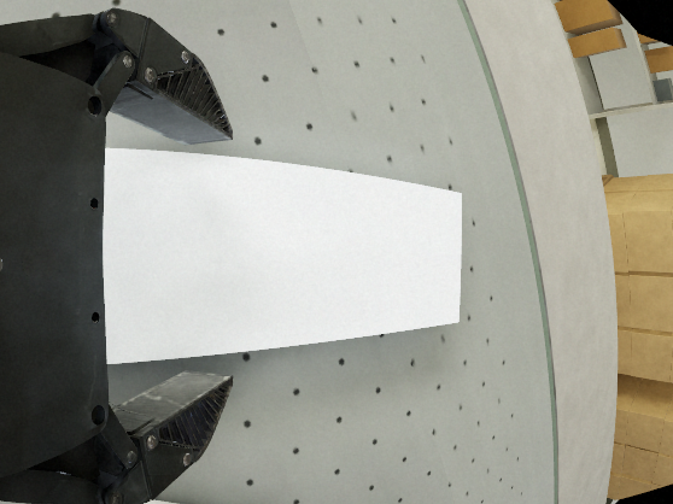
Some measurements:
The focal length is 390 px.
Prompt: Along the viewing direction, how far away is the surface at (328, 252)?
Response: 22.8 centimetres.

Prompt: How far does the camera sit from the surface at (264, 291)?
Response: 20.5 centimetres.

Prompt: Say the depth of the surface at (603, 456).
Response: 67.1 centimetres.

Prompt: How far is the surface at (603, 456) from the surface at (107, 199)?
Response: 101.8 centimetres.

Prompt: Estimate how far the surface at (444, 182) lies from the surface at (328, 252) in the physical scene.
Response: 15.6 centimetres.

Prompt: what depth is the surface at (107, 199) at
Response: 16.1 centimetres.

